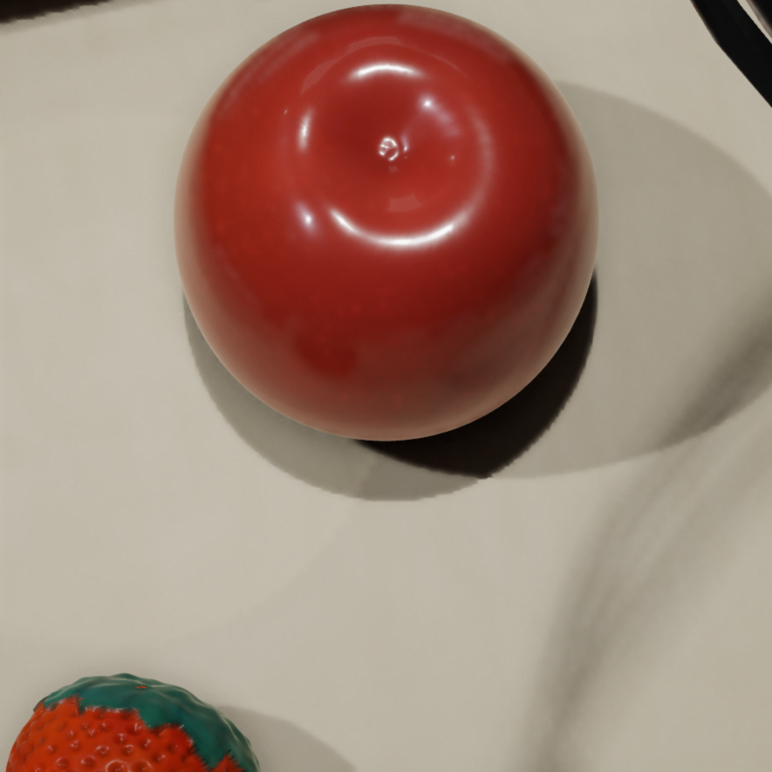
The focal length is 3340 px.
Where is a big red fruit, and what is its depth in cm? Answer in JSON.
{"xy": [319, 230], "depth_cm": 55.4}
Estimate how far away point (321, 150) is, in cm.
55.9
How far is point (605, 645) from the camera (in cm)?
60.2
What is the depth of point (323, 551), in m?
0.605
